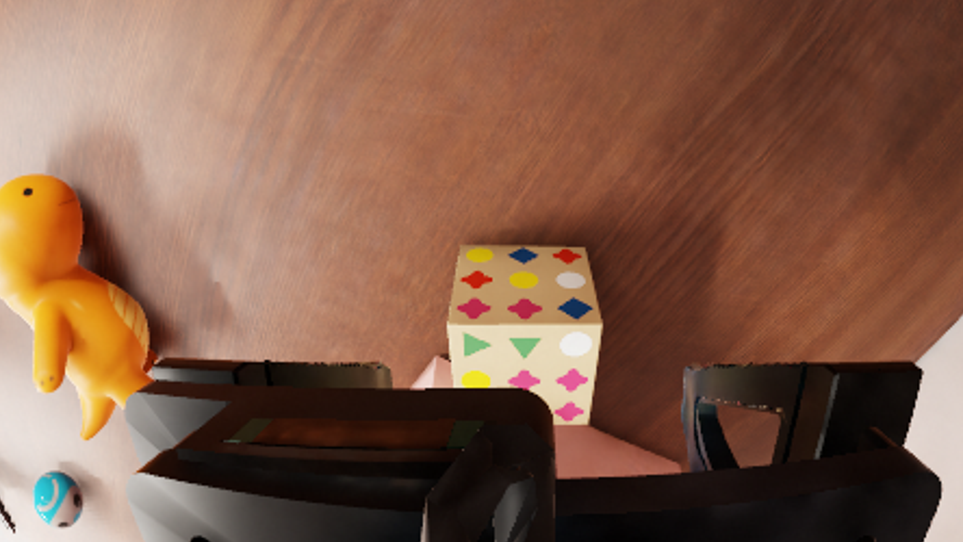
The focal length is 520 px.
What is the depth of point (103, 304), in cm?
19.2
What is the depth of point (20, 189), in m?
0.148
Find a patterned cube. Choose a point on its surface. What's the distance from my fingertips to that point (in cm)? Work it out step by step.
Where the fingertips would meet: pixel (536, 388), depth ≈ 15.1 cm
Patterned cube: pixel (525, 339), depth ≈ 18.4 cm
Forward = object depth − fingertip depth = 18.4 − 15.1 = 3.3 cm
Right of the fingertips ≈ -0.4 cm
Down from the fingertips ≈ -1.2 cm
Total distance = √(forward² + right² + down²) = √(3.3² + (-0.4)² + (-1.2)²) = 3.5 cm
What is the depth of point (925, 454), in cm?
26.2
